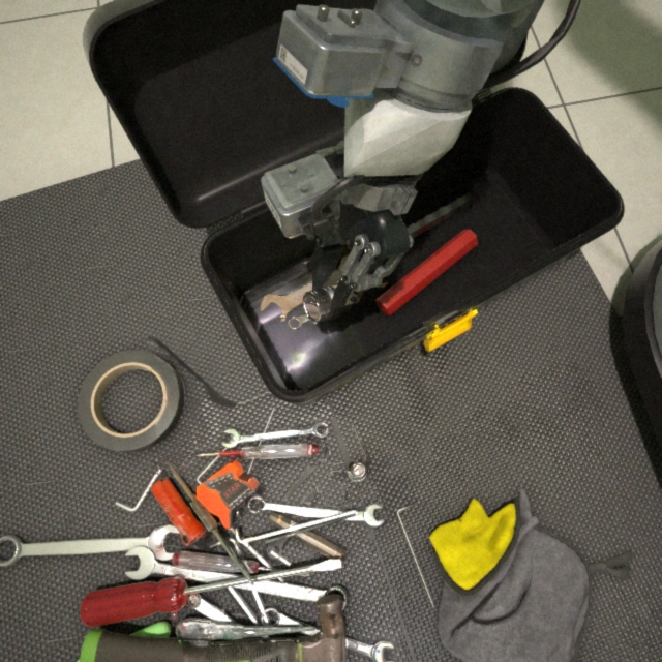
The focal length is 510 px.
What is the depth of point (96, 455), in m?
0.543
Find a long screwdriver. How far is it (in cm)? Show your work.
Position in the image: (108, 606)
Edge pixels: (79, 611), (248, 580)
Size in pixels = √((248 − 79)² + (611 − 580)²) = 172 px
True size ≈ 15.7 cm
Depth = focal length × true size ÷ size in pixels = 510 × 15.7 ÷ 172 = 46.6 cm
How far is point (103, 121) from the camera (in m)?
0.674
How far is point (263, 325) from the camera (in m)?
0.582
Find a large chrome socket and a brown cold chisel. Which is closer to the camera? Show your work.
Large chrome socket: pixel (323, 297), depth ≈ 45.1 cm
Brown cold chisel: pixel (303, 538), depth ≈ 50.5 cm
Depths: 45.1 < 50.5
Closer: large chrome socket
